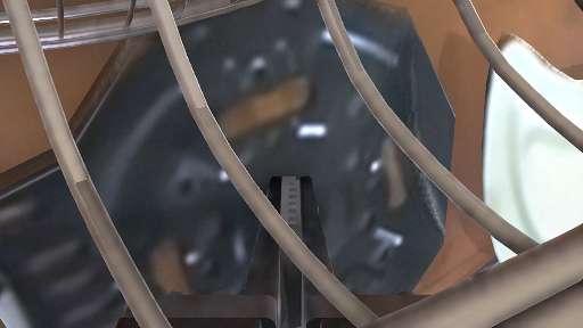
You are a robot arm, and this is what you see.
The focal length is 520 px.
(1) Is it pixel (30, 25) or pixel (315, 244) that's closer to the camera?
Solution: Pixel (30, 25).
(2) Does the metal fan guard seen at (133, 26) lie beyond 0.29 m of the camera? Write 1 for yes and 0 for no.
Solution: 0
(3) How far into the scene is pixel (441, 237), counting from the camera? Round it.
Solution: About 0.20 m.
